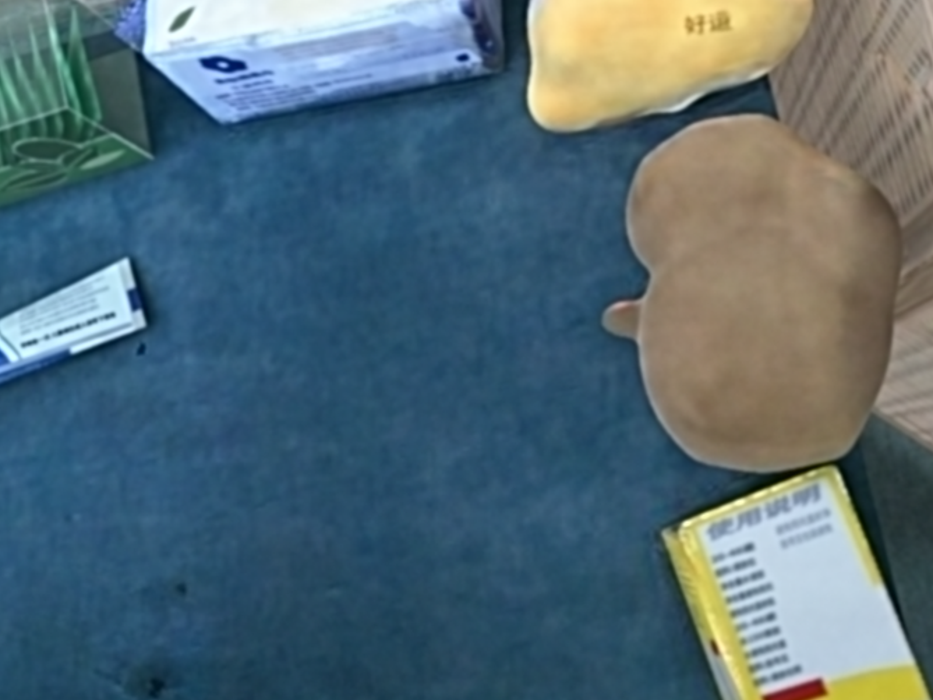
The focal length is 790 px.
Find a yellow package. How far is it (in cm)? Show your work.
Pixel: (774, 577)
Edges: (718, 684), (895, 614)
Apparent span = √((895 − 718)² + (684 − 614)²) = 190 px
True span ≈ 10.9 cm
Distance from the camera = focal length × true span ÷ apparent span = 790 × 10.9 ÷ 190 = 45.3 cm
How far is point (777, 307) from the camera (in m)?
0.41
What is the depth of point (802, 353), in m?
0.41
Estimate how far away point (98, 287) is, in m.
0.58
